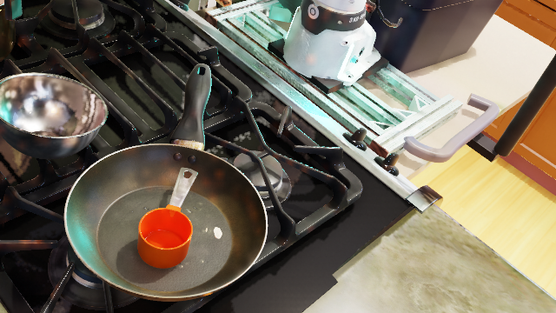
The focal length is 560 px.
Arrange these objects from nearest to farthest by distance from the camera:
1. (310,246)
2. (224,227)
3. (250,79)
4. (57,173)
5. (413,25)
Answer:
1. (224,227)
2. (57,173)
3. (310,246)
4. (250,79)
5. (413,25)

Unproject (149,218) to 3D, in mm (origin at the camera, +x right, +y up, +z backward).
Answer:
(-131, -63, -566)

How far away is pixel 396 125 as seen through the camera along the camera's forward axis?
1.04m

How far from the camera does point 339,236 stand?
0.72m

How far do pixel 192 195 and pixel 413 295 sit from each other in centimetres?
29.5

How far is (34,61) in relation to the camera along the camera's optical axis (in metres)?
0.80

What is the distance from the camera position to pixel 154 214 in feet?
1.86

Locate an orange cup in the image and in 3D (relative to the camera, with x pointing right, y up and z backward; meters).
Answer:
[162,232], at (-0.122, -0.080, -0.587)

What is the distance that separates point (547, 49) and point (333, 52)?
0.78 m

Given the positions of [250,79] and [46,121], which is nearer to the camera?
[46,121]

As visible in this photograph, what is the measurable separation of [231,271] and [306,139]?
0.30 meters

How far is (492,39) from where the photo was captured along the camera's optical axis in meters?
1.48

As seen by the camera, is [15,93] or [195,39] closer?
[15,93]

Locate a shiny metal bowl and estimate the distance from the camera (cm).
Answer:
(49, 101), 67.2 cm

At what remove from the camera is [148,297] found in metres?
0.49

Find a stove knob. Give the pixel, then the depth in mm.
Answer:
[353, 138], 887 mm

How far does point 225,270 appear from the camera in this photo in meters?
0.57

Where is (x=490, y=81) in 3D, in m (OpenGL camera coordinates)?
(0.503, 0.178, -1.316)

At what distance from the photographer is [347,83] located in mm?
1087

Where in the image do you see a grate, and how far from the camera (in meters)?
(343,180), 0.775 meters

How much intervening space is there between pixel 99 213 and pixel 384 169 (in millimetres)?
450

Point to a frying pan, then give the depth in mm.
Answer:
(213, 265), 573 mm
